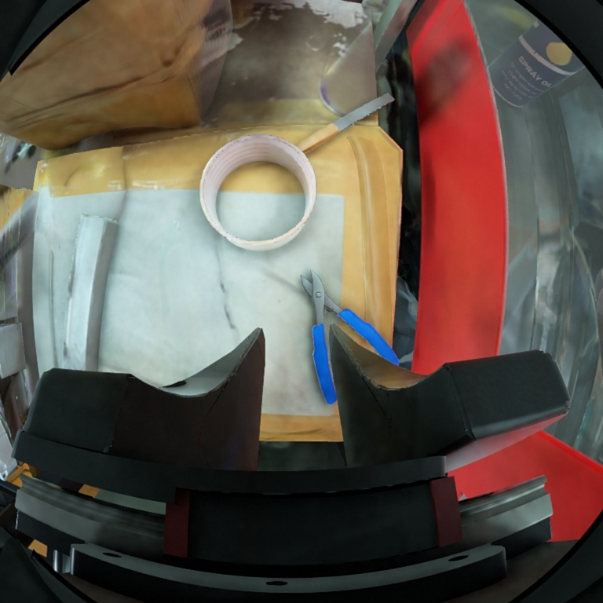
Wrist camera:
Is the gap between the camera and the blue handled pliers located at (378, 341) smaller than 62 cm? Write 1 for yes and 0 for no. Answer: 1
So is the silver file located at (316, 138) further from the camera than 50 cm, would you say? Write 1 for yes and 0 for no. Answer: 0
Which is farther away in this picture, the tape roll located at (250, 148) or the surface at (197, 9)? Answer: The tape roll located at (250, 148)
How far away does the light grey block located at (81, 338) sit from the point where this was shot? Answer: About 22.6 cm
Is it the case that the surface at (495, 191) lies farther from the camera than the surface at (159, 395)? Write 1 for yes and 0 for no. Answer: 1
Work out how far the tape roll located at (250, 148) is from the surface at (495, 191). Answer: About 18.8 cm
